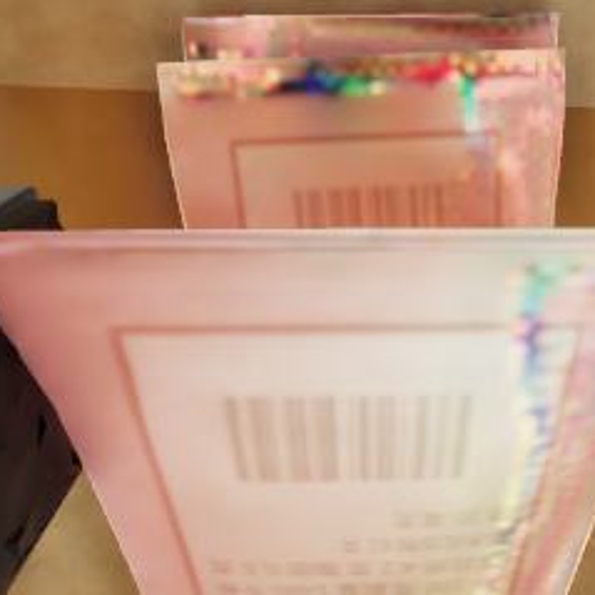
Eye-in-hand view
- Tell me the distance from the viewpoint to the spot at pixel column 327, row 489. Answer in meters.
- about 0.09m
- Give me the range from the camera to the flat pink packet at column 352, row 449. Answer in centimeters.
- about 8cm
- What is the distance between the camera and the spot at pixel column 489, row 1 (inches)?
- about 6in
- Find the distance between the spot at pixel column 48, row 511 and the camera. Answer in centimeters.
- about 9cm
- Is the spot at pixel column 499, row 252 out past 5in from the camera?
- no
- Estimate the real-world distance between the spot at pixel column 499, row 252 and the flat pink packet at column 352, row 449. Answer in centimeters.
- about 2cm
